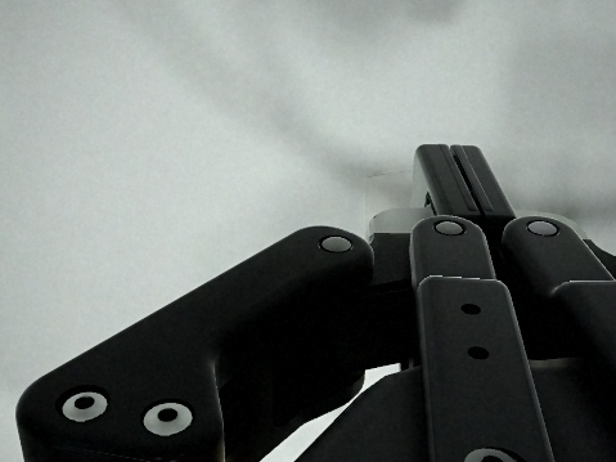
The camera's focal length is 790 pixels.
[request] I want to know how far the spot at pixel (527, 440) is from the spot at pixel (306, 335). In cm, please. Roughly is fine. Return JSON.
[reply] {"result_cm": 5}
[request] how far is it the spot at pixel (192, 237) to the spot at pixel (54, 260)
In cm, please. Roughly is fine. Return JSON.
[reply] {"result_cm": 5}
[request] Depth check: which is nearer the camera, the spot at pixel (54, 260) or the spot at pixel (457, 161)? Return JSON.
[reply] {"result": "spot at pixel (457, 161)"}
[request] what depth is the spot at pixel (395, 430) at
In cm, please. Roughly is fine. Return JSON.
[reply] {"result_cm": 9}
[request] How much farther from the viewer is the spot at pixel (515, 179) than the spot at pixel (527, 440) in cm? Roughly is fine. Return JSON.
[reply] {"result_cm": 18}
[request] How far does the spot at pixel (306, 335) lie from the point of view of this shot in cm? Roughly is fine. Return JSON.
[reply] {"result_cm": 12}
